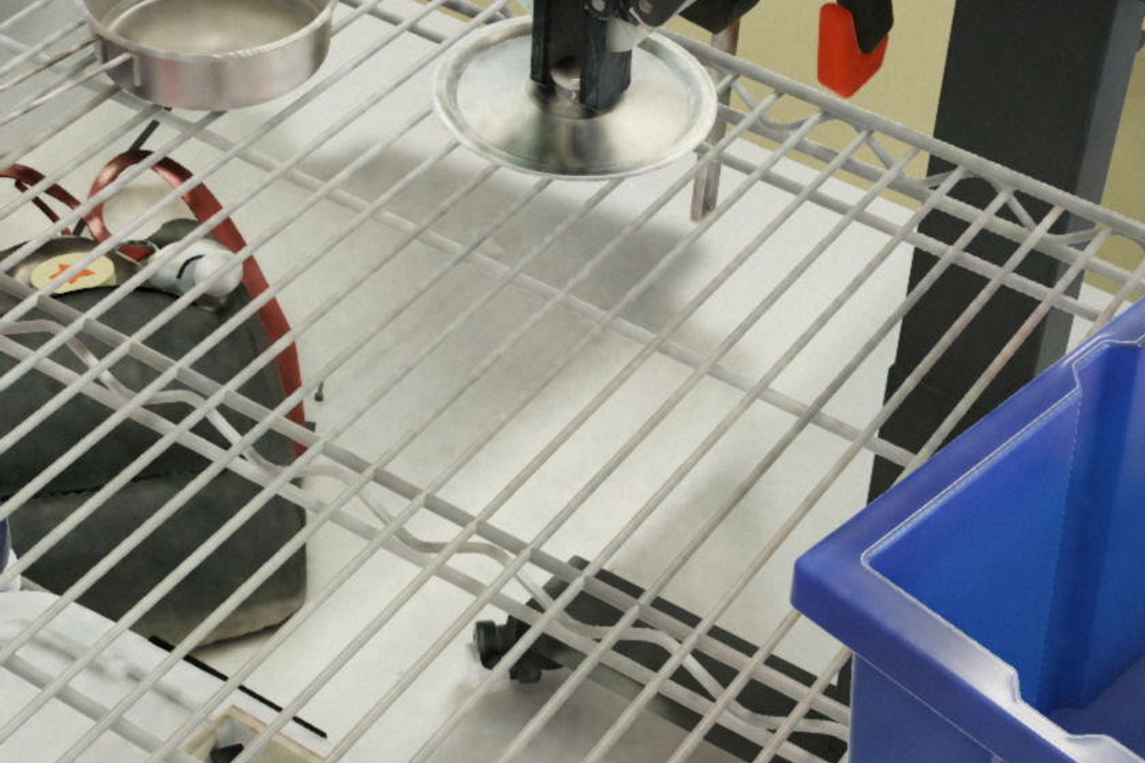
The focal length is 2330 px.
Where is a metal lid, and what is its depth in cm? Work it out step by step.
Position in the image: (537, 122)
Opposite edges: (430, 82), (714, 120)
Apparent size = √((714 - 430)² + (120 - 82)²) = 287 px
Physical size ≈ 9.9 cm
Distance from the camera = focal length × physical size / apparent size = 2330 × 9.9 / 287 = 80.4 cm
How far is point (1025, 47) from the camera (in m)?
1.077
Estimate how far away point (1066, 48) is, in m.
1.064
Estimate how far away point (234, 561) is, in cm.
157.3
